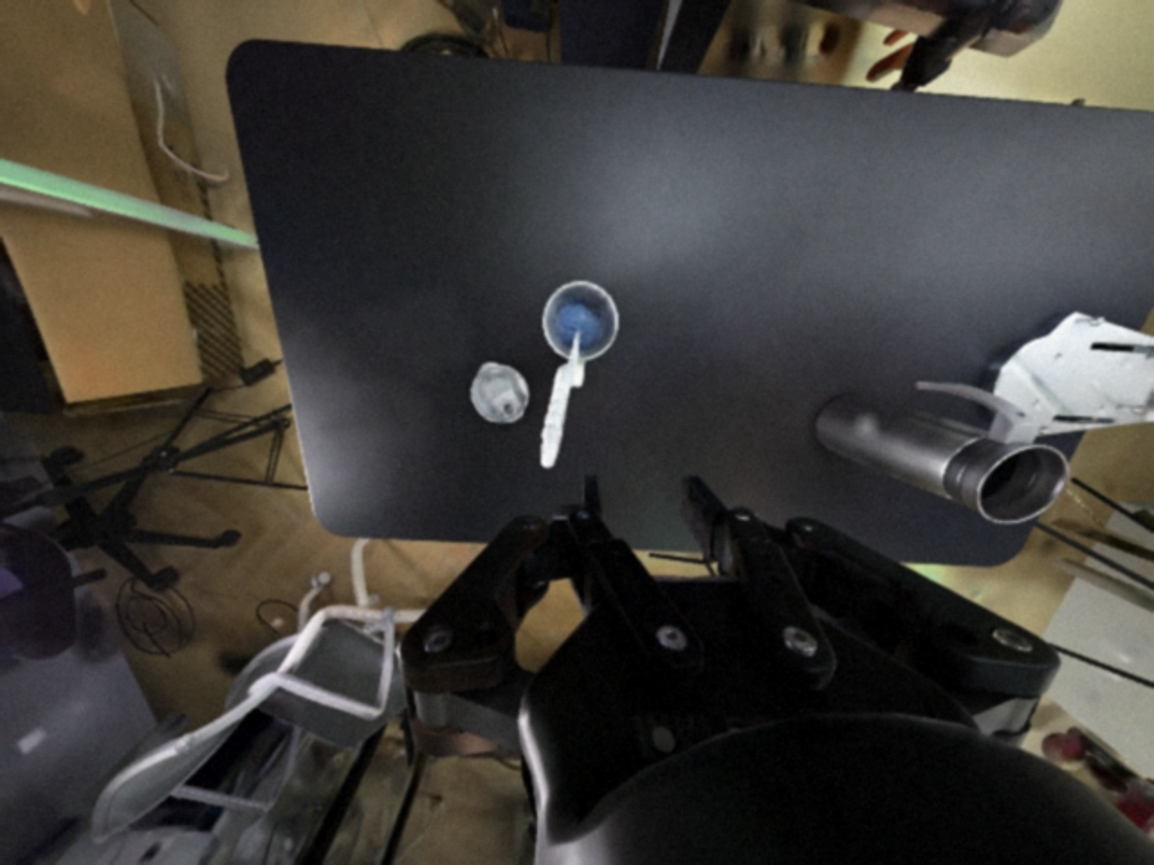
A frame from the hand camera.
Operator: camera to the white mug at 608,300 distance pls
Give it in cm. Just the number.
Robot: 37.6
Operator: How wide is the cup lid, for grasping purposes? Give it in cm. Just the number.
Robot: 8.7
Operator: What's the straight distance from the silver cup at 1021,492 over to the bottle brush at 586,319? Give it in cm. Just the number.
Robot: 49.9
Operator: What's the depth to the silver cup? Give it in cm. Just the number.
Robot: 35.5
